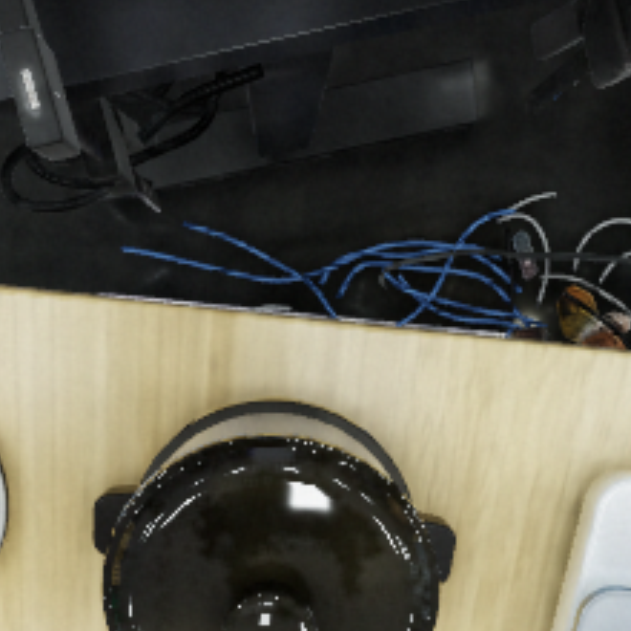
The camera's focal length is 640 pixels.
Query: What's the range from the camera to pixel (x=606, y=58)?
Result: 38.4 centimetres
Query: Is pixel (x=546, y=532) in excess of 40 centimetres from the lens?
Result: no
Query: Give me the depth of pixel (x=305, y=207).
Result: 106.9 centimetres
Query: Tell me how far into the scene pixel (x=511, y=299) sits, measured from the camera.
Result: 106.3 centimetres
